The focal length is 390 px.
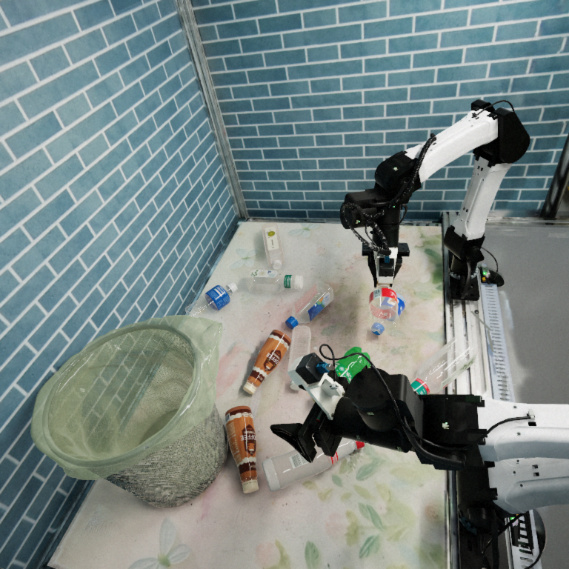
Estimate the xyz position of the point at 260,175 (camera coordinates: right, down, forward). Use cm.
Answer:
(-8.6, -38.9, 138.9)

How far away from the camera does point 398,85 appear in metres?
1.07

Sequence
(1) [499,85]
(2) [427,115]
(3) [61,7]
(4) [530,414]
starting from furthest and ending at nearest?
(2) [427,115] → (1) [499,85] → (3) [61,7] → (4) [530,414]

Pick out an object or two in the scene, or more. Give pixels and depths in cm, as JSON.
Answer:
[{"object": "brown plastic bottle", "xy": [238, 438], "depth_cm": 78.9}, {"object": "clear plastic bottle", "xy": [380, 315], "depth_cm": 77.6}, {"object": "grey bin", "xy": [120, 477], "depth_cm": 61.9}]

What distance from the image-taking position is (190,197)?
117.6cm

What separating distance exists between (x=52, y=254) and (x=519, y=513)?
0.88m

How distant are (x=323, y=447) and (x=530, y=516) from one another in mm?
407

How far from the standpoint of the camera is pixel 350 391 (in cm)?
48.8

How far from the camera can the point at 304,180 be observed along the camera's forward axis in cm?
135.4

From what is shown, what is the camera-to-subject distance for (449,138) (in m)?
0.76

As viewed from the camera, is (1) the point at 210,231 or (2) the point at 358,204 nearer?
(2) the point at 358,204

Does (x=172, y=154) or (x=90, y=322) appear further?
(x=172, y=154)

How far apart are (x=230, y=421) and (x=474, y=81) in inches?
40.82

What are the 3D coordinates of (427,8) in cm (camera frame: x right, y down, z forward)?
(34.3, -66.0, 93.2)

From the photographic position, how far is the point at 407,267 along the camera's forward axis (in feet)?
3.77

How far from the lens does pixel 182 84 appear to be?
110.3 cm

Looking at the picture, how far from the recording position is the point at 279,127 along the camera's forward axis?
1.24 meters

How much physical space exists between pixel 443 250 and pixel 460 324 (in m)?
0.31
